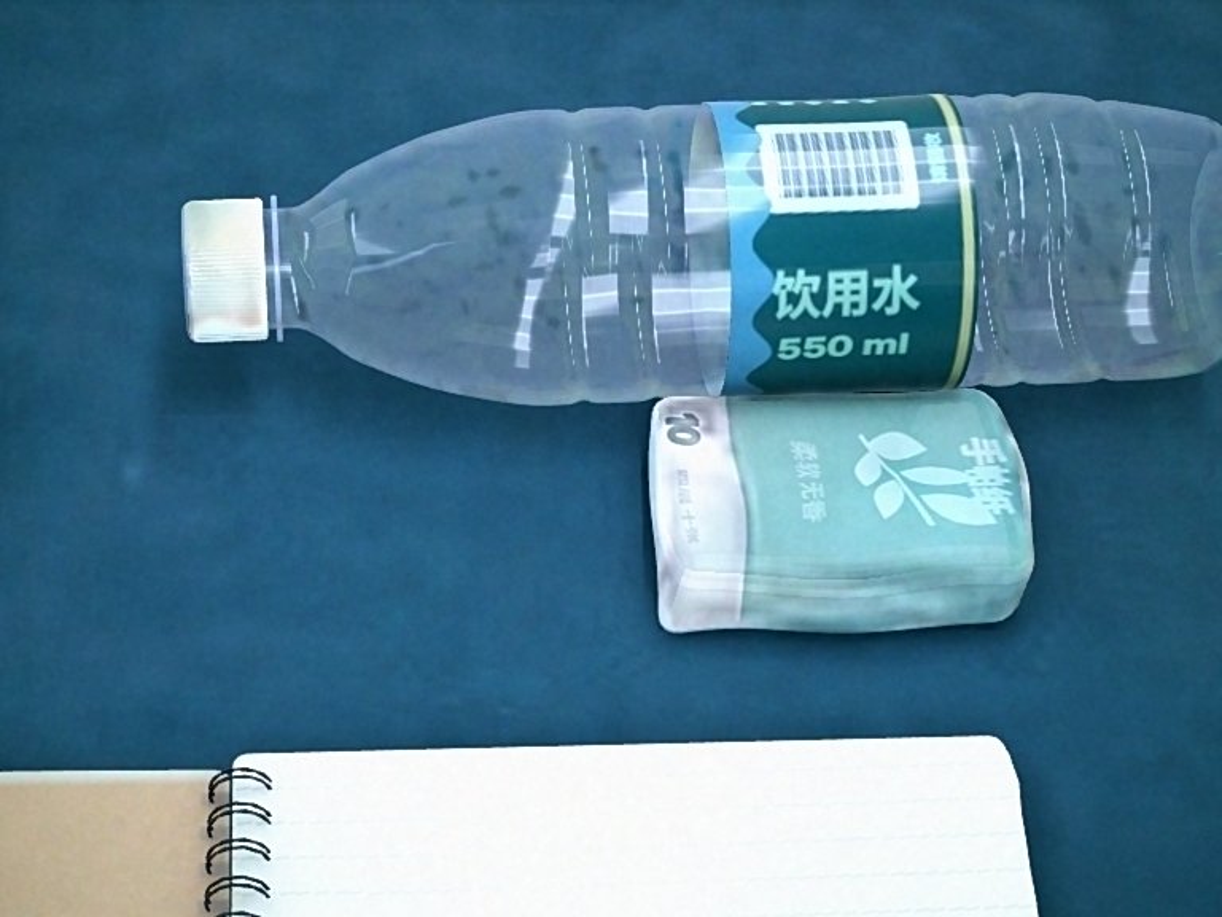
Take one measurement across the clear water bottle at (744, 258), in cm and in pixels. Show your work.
Actual size ≈ 6.3 cm
Edge pixels: (739, 102), (750, 394)
Apparent size = √((750 - 739)² + (394 - 102)²) = 292 px
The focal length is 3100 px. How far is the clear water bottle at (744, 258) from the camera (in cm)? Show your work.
Depth = focal length · actual size / apparent size = 3100 · 6.3 / 292 = 66.9 cm
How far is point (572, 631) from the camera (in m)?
0.65
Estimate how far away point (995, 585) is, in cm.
64.3
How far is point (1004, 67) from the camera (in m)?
0.78
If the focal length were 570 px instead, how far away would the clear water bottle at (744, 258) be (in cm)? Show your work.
Depth = focal length · actual size / apparent size = 570 · 6.3 / 292 = 12.3 cm
